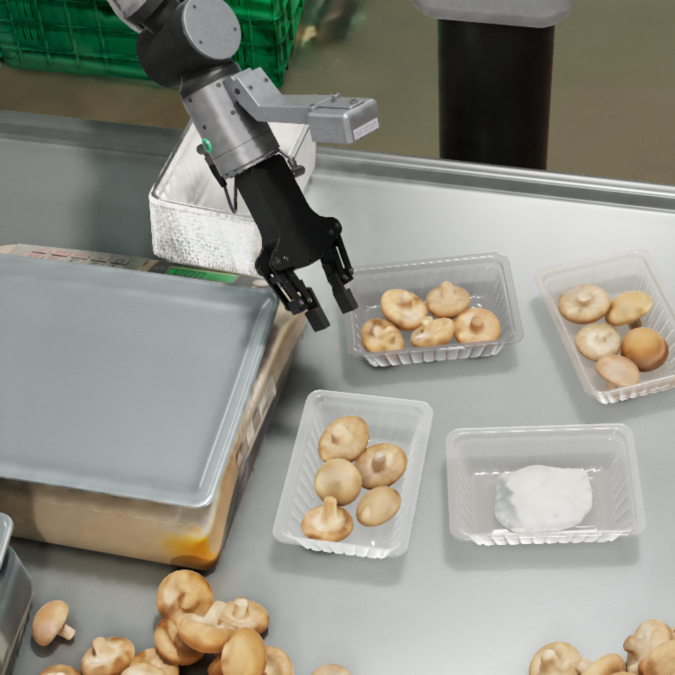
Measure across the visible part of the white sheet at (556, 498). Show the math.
Actual span ≈ 8.6 cm
Edge pixels: (495, 498), (592, 498)
Span in pixels = 592 - 495 = 97 px
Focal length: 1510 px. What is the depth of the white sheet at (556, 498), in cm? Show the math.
Distance = focal length × actual span / span in pixels = 1510 × 8.6 / 97 = 133.9 cm
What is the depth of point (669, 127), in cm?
276.3
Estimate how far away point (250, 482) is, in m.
1.395
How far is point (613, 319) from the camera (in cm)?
145.8
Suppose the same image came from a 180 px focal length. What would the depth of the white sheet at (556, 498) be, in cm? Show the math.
Distance = focal length × actual span / span in pixels = 180 × 8.6 / 97 = 16.0 cm
